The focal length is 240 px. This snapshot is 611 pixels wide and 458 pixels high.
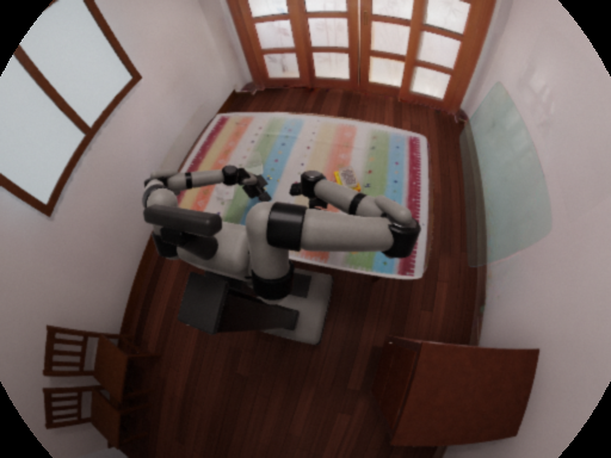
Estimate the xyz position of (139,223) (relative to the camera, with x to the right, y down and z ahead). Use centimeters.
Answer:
(-148.5, -4.8, 173.3)

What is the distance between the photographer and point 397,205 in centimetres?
44.0

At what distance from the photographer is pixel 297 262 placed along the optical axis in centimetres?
175.4

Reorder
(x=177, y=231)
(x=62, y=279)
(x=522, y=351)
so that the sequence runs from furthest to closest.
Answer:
(x=62, y=279) > (x=522, y=351) > (x=177, y=231)

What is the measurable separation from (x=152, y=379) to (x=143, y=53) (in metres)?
2.798

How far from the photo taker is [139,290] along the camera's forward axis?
179.5 centimetres

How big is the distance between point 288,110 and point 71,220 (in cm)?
237.1

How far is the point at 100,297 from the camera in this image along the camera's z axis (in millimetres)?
1363

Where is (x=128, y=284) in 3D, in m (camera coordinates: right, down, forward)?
(-1.611, 0.504, 1.673)

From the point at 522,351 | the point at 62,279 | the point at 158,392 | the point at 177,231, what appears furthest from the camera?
the point at 158,392

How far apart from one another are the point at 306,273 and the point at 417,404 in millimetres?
1043

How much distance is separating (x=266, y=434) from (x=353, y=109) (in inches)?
124.22

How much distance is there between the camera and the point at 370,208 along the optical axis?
499mm

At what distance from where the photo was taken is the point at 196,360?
153.4 centimetres

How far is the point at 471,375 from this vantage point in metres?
0.668

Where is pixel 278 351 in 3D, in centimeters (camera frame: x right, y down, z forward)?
(-19.2, 87.4, 151.7)

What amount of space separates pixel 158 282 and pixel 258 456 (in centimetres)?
173.3

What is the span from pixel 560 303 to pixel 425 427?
0.847m

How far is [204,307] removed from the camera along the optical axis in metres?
0.482

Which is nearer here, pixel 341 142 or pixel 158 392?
pixel 341 142

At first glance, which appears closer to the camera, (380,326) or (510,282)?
(510,282)

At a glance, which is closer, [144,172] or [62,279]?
[62,279]

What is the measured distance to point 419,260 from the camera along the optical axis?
91.4 cm
